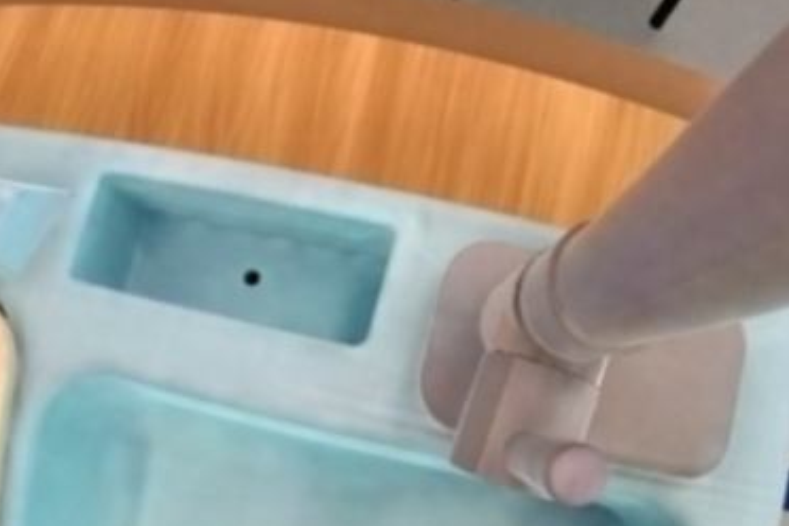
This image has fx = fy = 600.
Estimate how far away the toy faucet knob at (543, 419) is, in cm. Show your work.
True span ≈ 2.4 cm
Edge pixels: (520, 491), (560, 369)
Span in pixels = sqrt((560 - 520)^2 + (491 - 369)^2) = 128 px
Distance = focal length * true span / span in pixels = 600 * 2.4 / 128 = 11.2 cm
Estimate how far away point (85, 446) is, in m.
0.177
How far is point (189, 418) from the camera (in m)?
0.199
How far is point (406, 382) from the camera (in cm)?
15.8
